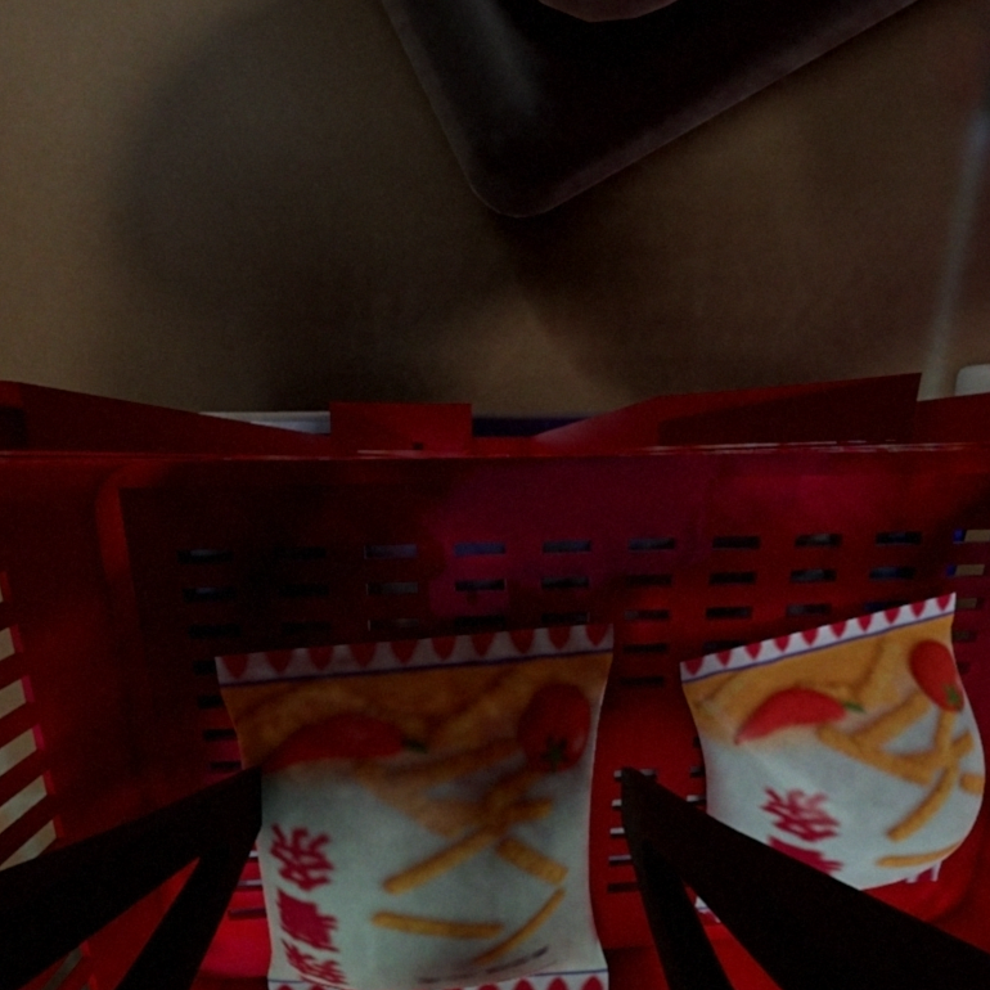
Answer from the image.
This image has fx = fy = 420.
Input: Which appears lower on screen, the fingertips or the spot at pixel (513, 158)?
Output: The fingertips
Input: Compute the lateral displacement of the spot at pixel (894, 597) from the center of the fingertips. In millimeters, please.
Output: Right by 139 mm
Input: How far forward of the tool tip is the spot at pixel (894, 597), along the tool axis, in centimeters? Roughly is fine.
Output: Roughly 3 cm
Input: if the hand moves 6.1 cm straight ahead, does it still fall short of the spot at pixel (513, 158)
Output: No
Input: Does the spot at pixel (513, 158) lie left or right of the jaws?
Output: Right
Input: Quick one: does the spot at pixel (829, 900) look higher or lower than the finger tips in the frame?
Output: Lower
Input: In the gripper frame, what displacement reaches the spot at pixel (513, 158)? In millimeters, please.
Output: Right by 20 mm, up by 177 mm, forward by 25 mm
